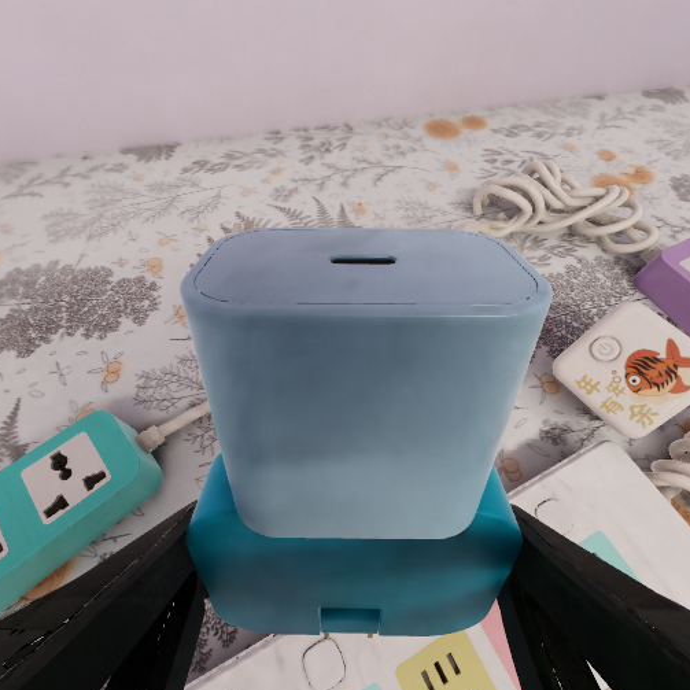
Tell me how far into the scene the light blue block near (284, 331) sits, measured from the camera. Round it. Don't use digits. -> four centimetres
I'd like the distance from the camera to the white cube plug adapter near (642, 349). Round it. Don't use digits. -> twenty centimetres
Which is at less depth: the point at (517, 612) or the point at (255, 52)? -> the point at (517, 612)
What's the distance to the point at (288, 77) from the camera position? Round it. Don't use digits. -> thirty-seven centimetres
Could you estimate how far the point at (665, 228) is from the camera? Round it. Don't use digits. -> thirty-five centimetres
